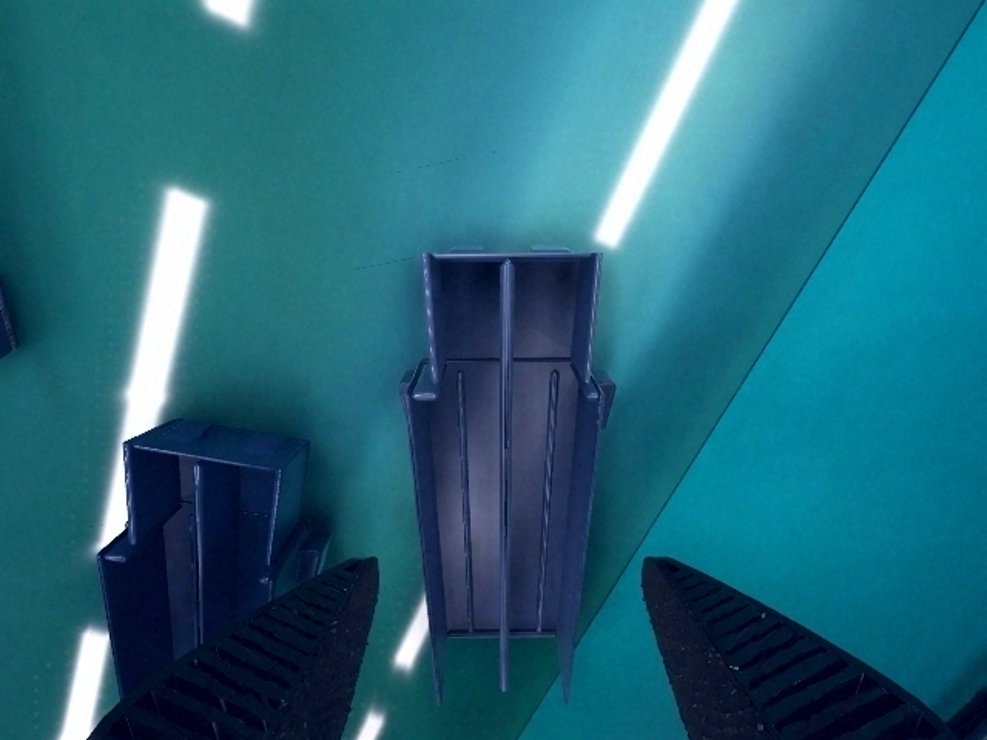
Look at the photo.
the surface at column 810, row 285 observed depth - 13.2 centimetres
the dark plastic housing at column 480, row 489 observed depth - 15.1 centimetres
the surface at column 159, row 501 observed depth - 14.0 centimetres
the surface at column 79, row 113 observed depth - 11.8 centimetres
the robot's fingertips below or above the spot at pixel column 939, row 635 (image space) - Above
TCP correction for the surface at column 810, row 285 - Right 7.9 centimetres, up 5.9 centimetres
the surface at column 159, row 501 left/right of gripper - Left
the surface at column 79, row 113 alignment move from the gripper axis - Left 10.2 centimetres, up 10.0 centimetres
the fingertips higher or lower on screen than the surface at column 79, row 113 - Lower
